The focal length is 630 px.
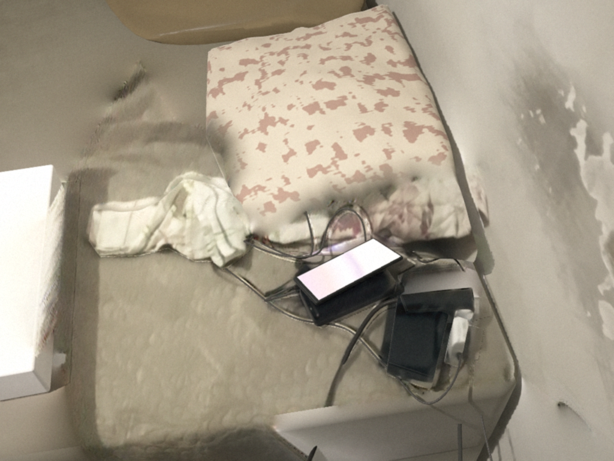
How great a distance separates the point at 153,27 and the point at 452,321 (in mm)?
1015

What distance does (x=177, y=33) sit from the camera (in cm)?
145.0

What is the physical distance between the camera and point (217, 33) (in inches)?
57.34

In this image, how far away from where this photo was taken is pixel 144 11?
5.105 feet

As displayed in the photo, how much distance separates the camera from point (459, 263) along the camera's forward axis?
1.032 metres

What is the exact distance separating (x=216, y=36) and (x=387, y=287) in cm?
79.5

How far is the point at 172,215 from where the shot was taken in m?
1.088

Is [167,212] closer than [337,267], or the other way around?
[337,267]

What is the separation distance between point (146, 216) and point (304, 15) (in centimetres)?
65.9

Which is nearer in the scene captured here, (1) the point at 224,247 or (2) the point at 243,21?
(1) the point at 224,247

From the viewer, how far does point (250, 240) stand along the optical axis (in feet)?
3.517

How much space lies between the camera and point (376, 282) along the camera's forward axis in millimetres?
980

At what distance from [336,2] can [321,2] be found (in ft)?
0.114

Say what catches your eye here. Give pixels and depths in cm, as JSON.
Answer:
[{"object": "white charger plug", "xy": [456, 343], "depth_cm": 88.9}, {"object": "black rectangular block", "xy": [381, 281], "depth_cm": 98.1}, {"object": "black power adapter", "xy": [417, 356], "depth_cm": 89.1}, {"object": "pale cloth", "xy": [212, 219], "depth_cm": 106.9}, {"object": "smartphone", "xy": [339, 280], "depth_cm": 97.4}]

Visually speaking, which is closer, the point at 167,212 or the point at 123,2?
the point at 167,212

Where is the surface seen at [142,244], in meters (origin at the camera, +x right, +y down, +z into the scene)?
(-0.277, 0.023, 1.064)

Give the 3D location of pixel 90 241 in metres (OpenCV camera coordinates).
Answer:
(-0.370, 0.018, 1.081)

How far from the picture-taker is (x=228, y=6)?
60.43 inches
